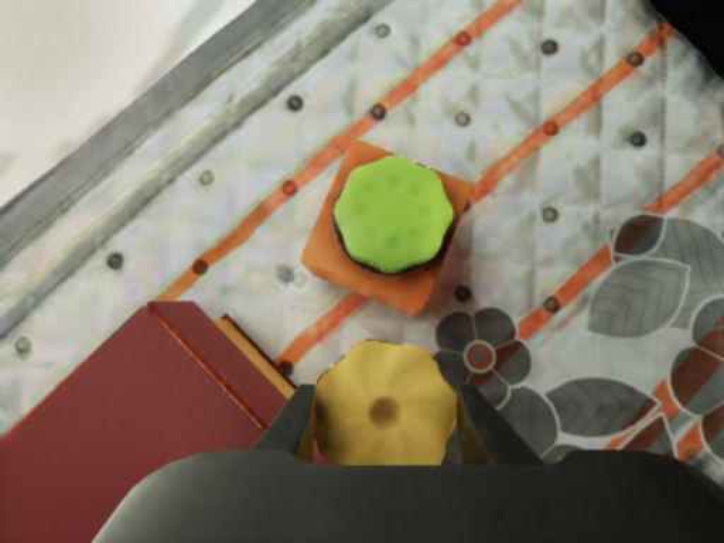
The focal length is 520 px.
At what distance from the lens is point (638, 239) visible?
0.908 ft

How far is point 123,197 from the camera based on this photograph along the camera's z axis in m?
0.283

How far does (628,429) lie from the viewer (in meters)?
0.265

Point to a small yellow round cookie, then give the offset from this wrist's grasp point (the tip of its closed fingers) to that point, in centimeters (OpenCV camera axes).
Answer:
[368, 407], offset (-0.3, 0.2, -0.4)

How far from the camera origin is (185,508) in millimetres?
31

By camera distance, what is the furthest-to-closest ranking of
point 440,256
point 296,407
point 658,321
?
point 658,321 > point 440,256 > point 296,407

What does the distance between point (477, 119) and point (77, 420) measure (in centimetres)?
23.6

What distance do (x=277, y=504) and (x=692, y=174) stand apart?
317mm

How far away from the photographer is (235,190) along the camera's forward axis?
28.4 cm

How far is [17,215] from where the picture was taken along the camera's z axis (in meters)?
0.282

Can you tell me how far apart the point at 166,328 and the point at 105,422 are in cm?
3.5

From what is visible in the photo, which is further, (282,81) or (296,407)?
(282,81)

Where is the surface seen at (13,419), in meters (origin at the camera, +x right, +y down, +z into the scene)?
(-0.181, 0.077, 0.270)

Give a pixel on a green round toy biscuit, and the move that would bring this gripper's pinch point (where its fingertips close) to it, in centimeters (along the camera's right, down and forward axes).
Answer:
(389,201), offset (0.6, -6.3, 5.6)

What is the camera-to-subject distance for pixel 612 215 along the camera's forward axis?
27.9 centimetres

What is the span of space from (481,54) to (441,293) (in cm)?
13.6

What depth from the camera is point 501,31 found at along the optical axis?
0.292 meters

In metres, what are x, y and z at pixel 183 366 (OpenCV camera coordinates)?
(-0.059, 0.031, 0.171)
